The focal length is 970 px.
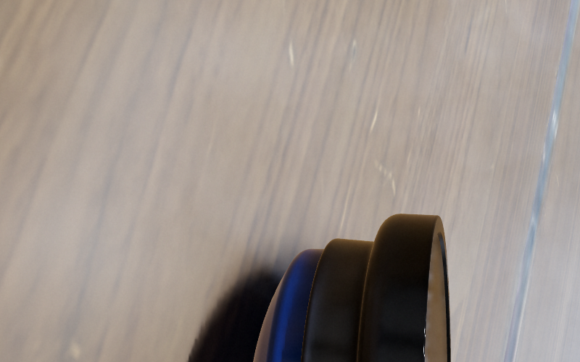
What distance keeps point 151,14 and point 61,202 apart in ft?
0.14

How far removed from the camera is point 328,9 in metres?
0.25

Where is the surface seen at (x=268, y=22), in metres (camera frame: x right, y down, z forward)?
(-0.005, -0.036, 0.222)

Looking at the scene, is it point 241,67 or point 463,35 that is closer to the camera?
point 241,67

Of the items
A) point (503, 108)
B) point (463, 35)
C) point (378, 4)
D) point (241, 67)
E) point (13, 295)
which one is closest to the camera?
point (13, 295)

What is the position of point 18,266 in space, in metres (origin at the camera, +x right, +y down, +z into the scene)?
(-0.043, 0.014, 0.156)

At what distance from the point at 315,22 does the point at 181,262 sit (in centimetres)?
7.8

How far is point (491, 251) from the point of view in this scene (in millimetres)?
391

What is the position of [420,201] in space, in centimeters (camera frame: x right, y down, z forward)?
(4.2, 0.7, 31.5)

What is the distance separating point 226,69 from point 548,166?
0.974 ft

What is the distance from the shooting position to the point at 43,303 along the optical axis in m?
0.16

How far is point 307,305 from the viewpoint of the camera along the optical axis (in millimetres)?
194

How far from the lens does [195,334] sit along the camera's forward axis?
20.3cm

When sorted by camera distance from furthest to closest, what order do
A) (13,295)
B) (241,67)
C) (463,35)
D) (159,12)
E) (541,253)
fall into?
(541,253) → (463,35) → (241,67) → (159,12) → (13,295)

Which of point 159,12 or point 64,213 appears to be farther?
point 159,12

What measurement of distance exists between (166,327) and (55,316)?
0.03 meters

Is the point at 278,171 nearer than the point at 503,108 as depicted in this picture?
Yes

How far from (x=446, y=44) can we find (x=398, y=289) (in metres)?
0.16

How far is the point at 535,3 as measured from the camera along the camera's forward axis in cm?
42.8

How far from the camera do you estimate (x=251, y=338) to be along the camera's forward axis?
223 millimetres

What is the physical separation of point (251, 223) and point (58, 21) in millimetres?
75

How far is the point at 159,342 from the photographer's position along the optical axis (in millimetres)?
192

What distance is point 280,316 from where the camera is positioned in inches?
7.60
